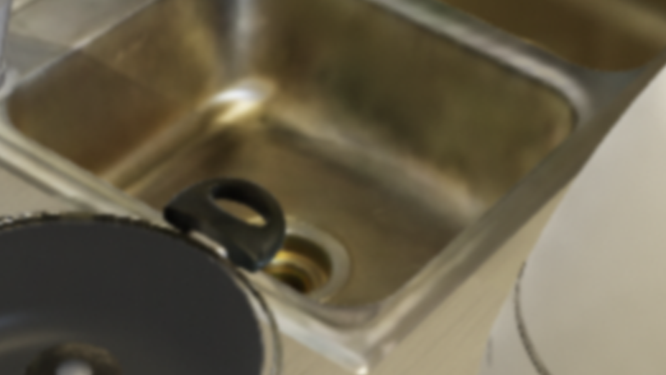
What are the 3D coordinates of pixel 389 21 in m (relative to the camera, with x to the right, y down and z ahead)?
(0.049, -0.146, 1.597)

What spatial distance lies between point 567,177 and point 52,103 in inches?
16.87

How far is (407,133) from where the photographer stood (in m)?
1.640

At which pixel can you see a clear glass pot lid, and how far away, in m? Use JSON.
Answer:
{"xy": [118, 309], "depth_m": 1.130}

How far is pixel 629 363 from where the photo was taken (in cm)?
52.1

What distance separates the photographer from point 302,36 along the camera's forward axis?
65.52 inches

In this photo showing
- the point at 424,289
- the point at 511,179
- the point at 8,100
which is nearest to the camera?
the point at 424,289

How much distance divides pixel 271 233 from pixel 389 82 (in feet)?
1.561

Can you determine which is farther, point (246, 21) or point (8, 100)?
point (246, 21)

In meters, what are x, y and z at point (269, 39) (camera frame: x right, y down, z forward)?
(-0.059, -0.137, 1.685)

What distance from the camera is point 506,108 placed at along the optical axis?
5.124 feet

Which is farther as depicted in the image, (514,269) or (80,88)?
(80,88)

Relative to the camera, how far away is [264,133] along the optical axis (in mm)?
1706

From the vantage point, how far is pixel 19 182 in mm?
1358

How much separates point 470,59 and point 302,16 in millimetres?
178

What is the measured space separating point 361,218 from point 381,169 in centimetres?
6.0

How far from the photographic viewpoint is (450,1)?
1.916 meters

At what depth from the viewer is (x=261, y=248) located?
3.830 feet
